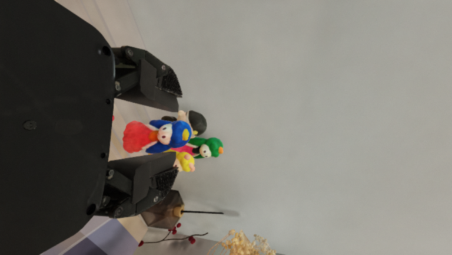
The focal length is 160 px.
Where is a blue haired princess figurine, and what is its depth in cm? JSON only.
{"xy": [156, 134], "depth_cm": 21.7}
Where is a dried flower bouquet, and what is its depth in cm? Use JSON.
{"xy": [238, 247], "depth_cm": 19.5}
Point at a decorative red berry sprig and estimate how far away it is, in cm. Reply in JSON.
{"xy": [192, 238], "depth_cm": 41.5}
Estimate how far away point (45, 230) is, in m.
0.05
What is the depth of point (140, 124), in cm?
23.4
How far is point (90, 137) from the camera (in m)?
0.06
